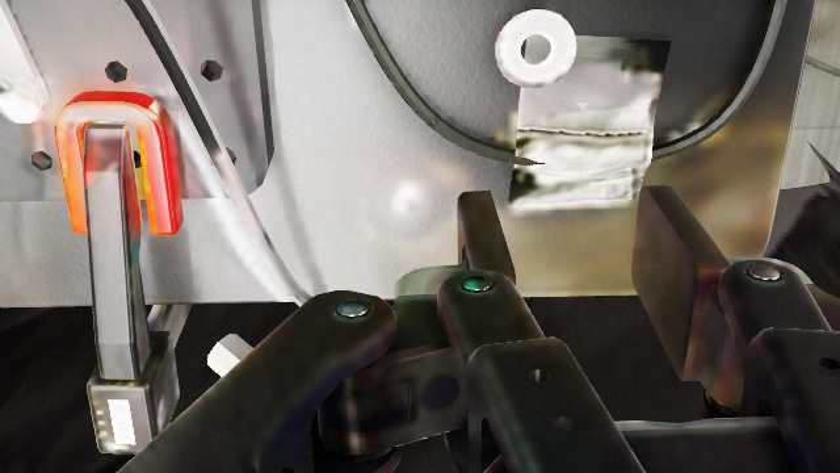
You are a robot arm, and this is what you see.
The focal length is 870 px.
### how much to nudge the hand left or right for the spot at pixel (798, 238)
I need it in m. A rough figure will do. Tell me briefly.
Should be 0.20 m right.

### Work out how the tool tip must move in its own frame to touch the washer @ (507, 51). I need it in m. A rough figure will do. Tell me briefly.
It needs 0.00 m left, 0.02 m up and 0.08 m forward.

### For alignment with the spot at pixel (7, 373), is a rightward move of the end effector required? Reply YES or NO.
NO

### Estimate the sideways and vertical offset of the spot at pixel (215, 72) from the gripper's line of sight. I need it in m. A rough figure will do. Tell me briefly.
0.08 m left and 0.01 m up.

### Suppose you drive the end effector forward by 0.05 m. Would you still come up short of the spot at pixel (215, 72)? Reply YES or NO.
YES

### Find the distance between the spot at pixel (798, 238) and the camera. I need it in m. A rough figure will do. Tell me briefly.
The camera is 0.50 m from the spot at pixel (798, 238).

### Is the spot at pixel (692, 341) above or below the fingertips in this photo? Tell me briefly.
In the photo, the spot at pixel (692, 341) is below the fingertips.

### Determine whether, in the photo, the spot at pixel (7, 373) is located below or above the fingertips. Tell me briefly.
The spot at pixel (7, 373) appears below the fingertips in the photo.

